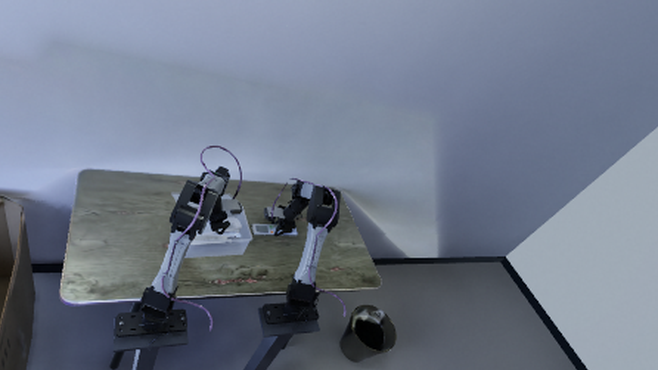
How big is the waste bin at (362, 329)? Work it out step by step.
Actual size ~ 32.1 cm
Opposite edges: (345, 356), (386, 315)
Apparent size = sqrt((386 - 345)**2 + (356 - 315)**2) = 58 px
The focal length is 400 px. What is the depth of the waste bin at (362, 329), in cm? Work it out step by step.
Distance from the camera = focal length * actual size / apparent size = 400 * 32.1 / 58 = 221.4 cm
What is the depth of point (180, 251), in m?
1.07
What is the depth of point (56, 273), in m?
1.99
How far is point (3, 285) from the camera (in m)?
1.85
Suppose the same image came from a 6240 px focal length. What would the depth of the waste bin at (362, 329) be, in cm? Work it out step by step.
Distance from the camera = focal length * actual size / apparent size = 6240 * 32.1 / 58 = 3453.5 cm
